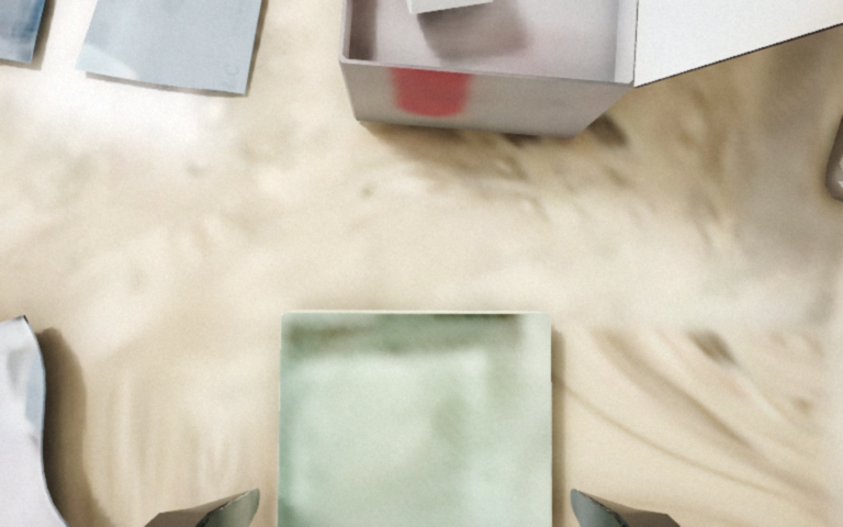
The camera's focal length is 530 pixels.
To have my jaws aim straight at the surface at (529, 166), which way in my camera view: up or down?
up
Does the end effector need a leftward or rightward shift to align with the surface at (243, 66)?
left
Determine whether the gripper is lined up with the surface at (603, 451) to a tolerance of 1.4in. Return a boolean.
False
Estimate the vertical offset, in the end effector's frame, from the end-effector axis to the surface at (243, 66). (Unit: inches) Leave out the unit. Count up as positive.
+5
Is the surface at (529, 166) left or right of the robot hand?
right
